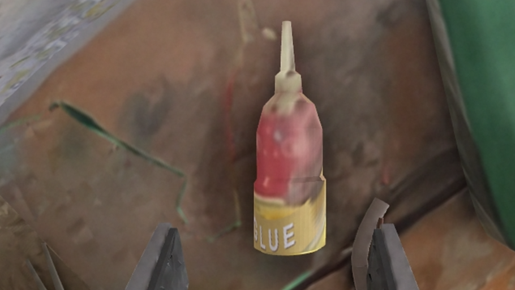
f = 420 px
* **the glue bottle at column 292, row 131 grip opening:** 0.03m
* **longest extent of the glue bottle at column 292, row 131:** 0.07m
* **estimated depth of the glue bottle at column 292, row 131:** 0.18m
